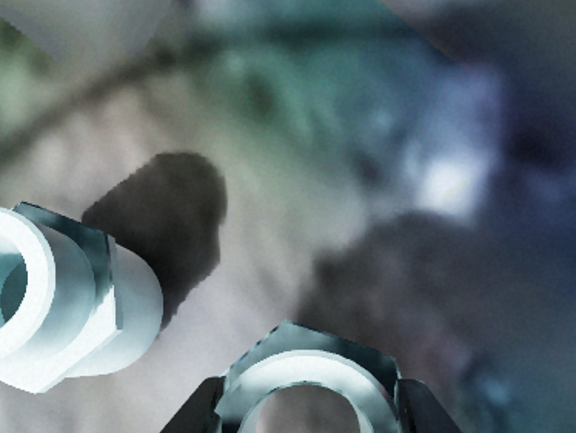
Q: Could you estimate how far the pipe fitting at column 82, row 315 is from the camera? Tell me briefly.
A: It's about 124 mm away.
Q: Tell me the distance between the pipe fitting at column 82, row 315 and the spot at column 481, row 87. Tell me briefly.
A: 113 mm or so.
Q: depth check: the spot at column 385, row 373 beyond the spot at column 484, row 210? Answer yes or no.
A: No.
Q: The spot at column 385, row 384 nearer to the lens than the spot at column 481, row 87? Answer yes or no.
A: Yes.
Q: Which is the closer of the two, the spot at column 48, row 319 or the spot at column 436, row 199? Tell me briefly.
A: The spot at column 48, row 319 is the nearer one.
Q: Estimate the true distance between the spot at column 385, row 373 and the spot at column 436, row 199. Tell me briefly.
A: About 75 mm, straight-line.
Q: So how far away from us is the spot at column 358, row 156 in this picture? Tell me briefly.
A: 174 mm or so.
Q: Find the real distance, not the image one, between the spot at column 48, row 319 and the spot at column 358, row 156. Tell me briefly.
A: Estimated: 90 mm.
